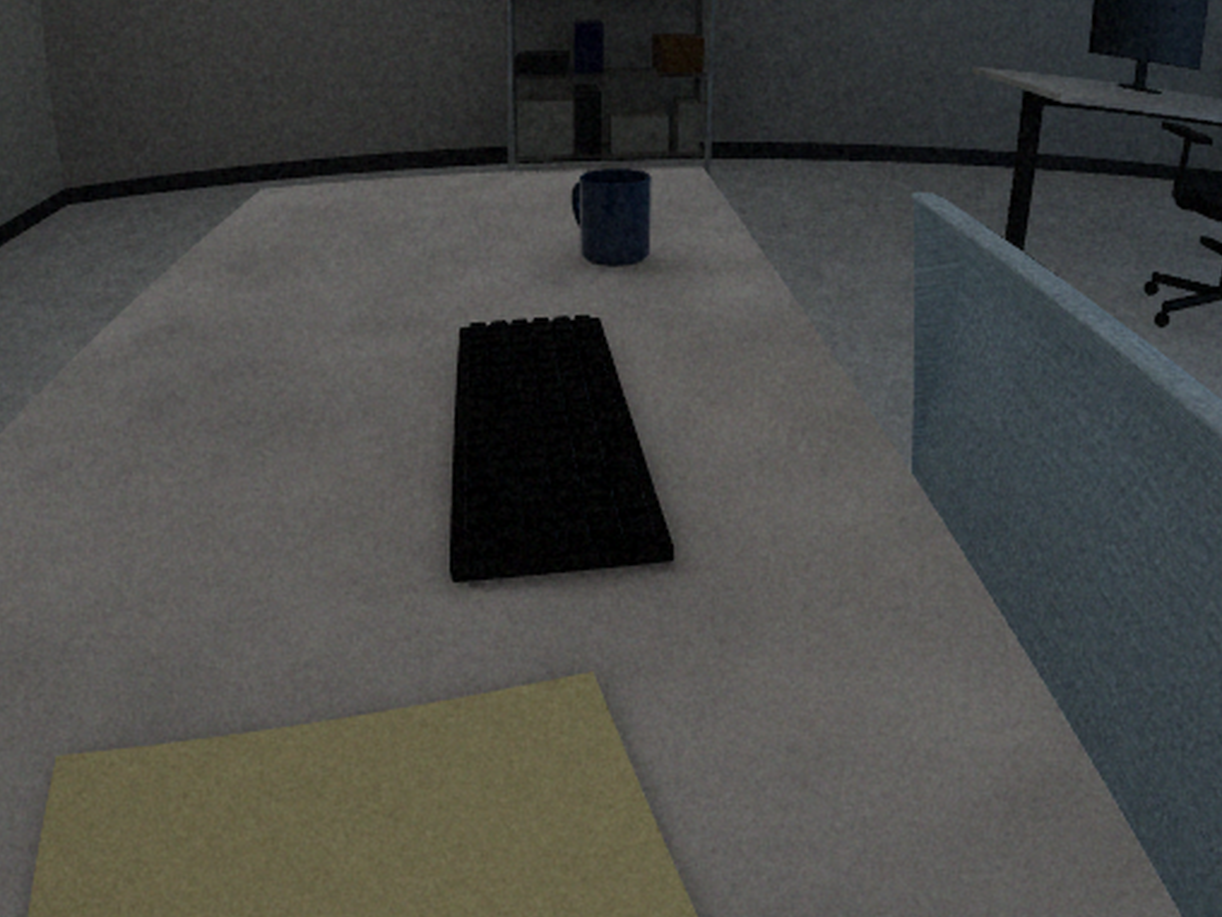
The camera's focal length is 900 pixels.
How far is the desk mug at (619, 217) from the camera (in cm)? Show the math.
Real size ≈ 8.3 cm
Edge pixels: (575, 217), (648, 217)
Size in the image = 648 − 575 = 73 px
Distance from the camera = focal length × real size ÷ size in the image = 900 × 8.3 ÷ 73 = 102.3 cm
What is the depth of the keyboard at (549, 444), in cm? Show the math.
Real size ≈ 12.9 cm
Edge pixels: (452, 453), (637, 437)
Size in the image = √((637 − 452)² + (453 − 437)²) = 186 px
Distance from the camera = focal length × real size ÷ size in the image = 900 × 12.9 ÷ 186 = 62.4 cm
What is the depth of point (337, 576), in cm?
49.6
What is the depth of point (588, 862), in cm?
33.1
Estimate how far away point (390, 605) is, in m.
0.476
